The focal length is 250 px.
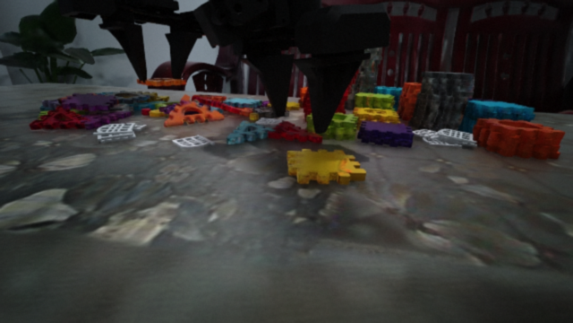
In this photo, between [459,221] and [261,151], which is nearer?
[459,221]

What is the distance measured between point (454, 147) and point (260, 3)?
0.752 ft

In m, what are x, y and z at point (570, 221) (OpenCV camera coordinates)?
(0.158, 0.033, 0.141)

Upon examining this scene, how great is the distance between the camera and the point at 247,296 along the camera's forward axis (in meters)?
0.089

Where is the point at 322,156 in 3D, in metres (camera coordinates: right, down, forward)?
(0.029, -0.004, 0.203)

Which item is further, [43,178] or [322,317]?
[43,178]

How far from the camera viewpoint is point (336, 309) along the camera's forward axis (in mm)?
86

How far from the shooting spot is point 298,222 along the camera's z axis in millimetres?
131

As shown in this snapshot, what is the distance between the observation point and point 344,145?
25.3 cm

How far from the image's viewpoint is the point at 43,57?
53.61 inches

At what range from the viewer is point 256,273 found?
9.9 centimetres

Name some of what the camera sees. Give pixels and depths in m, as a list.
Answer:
- gray block (472, 76): 0.279 m
- dark grey block (439, 91): 0.298 m
- yellow plain tile (326, 162): 0.191 m

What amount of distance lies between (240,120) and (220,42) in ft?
0.479

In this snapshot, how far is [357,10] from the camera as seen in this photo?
0.538ft

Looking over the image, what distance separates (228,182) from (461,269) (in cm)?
13.2

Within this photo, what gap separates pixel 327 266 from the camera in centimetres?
10.4

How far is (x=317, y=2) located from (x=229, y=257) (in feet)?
0.704
